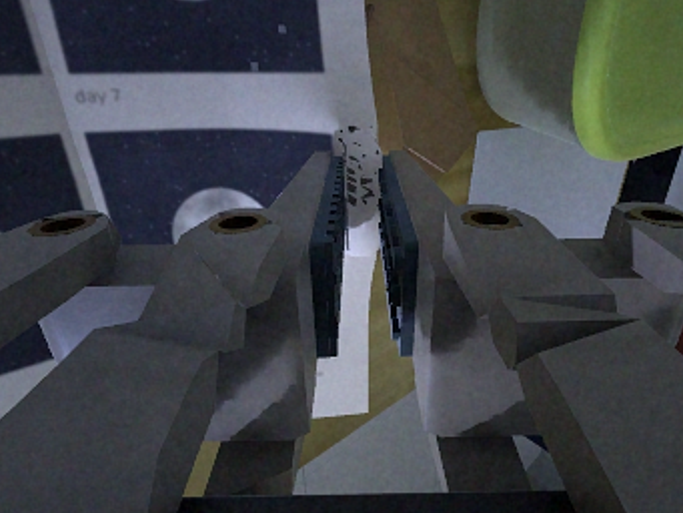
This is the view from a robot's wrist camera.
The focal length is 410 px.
Input: distance camera the green lid storage box at pixel column 537, row 87
Output: 19.3 cm.
Input: Depth reading at the spot at column 547, row 9?
Output: 17.5 cm.
Input: Is the spot at column 585, row 159 at a shallower depth than the spot at column 27, row 95?
Output: No.
Input: In this picture, how far from the camera is the spot at column 91, row 97?
Output: 10.7 cm.
Input: Depth of the spot at column 681, row 63 from the viewer?
Output: 23.0 cm.
Input: Work out how far the spot at column 183, row 159 is from the camera's viewpoint.
Output: 11.5 cm.
